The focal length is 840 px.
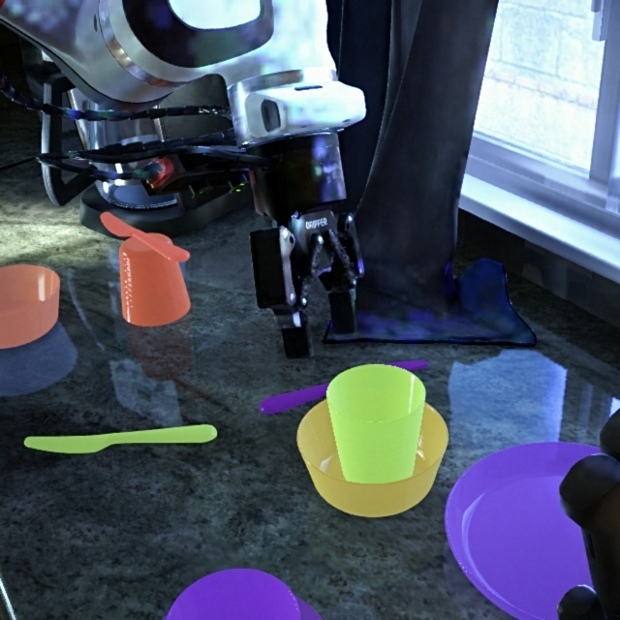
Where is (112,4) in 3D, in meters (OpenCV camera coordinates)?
(-0.136, -0.211, 0.582)

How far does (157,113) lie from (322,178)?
0.263 meters

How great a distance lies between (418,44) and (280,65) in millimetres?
244

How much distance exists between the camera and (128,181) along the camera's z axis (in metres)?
1.098

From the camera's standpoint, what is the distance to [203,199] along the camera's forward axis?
3.714 ft

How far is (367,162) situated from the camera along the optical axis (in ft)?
3.531

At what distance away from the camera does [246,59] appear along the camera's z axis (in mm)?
626

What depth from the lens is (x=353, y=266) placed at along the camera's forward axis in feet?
2.446

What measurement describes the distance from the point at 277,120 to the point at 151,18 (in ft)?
0.356

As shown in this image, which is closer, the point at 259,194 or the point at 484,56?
the point at 259,194

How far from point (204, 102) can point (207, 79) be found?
2.8 cm

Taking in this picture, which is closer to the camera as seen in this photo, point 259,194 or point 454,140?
point 259,194

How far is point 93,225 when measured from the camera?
1.150 m

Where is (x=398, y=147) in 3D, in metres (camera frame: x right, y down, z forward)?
(0.090, -0.166, 0.859)

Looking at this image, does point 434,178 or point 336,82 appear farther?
point 434,178

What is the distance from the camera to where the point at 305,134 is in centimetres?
64.8

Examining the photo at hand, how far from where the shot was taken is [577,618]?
301 mm
